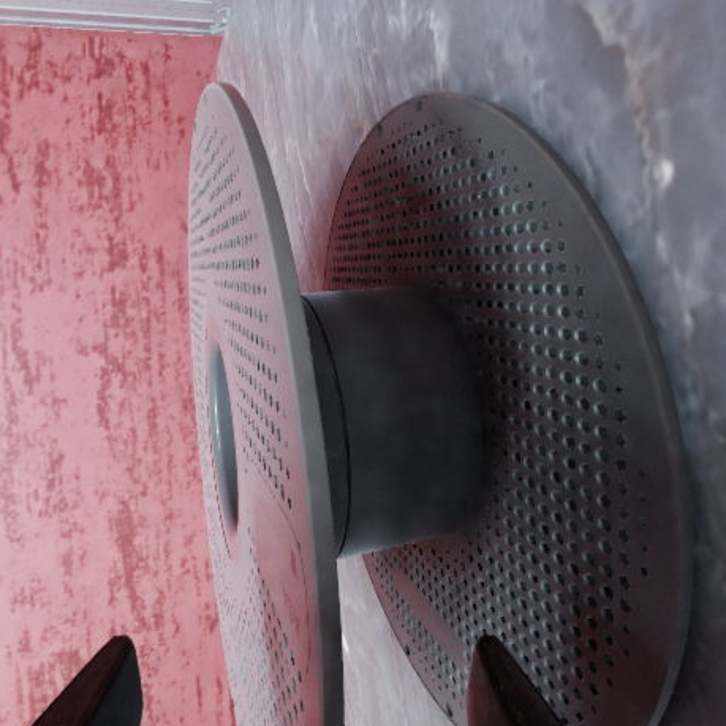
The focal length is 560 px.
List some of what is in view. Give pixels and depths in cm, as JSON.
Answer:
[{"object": "grey round spool", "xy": [468, 442], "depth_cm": 15.6}]

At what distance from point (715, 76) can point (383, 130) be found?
0.118 metres

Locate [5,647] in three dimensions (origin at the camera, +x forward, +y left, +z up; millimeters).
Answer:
(529, 327, -243)

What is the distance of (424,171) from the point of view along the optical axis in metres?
0.164

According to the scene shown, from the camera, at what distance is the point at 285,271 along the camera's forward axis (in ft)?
0.273

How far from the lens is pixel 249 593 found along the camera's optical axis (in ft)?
0.464

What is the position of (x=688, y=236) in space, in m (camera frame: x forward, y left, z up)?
(0.095, -0.053, 0.023)

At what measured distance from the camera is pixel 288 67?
0.967ft

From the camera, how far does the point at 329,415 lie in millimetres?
141

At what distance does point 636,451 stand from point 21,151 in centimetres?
59.0

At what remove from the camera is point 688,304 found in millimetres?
98

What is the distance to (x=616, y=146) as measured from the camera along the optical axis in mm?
105

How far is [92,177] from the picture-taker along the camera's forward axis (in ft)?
1.709
